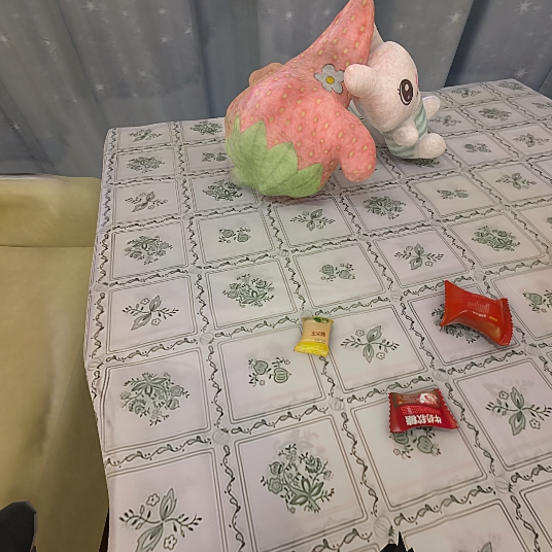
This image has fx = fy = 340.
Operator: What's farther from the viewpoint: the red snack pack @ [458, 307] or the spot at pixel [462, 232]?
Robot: the spot at pixel [462, 232]
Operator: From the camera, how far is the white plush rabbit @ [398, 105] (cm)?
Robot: 41.7 cm
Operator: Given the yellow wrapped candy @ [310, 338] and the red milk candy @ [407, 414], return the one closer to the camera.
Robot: the red milk candy
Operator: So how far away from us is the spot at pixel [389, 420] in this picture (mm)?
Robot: 292 mm
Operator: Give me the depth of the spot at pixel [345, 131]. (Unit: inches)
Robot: 14.5 in
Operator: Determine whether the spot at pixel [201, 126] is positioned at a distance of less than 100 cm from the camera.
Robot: yes
